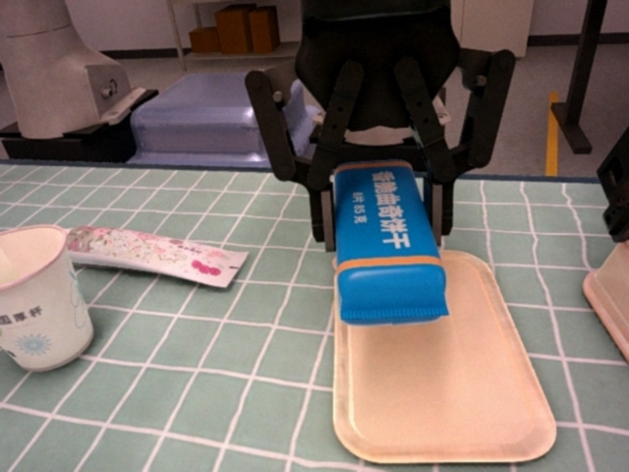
Query: What margin of depth does the white floral toothpaste tube at pixel (142, 249) have over the biscuit packet at pixel (375, 235)? Give it in millimeters. Answer in JSON.
Result: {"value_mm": 155}
Query: Say how far the biscuit packet at pixel (375, 235) is from the white floral toothpaste tube at pixel (142, 249). Give it in millimeters. Answer in JSON.
Result: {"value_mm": 236}
Query: Tell me how far it is between the surface at (323, 467) and the surface at (38, 378). Give it in millimeters. Answer in JSON.
Result: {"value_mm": 208}
Query: Please tell me whether the surface at (58, 186) or the surface at (38, 378) is farther from the camera. Answer in JSON.
Result: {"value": "surface at (58, 186)"}
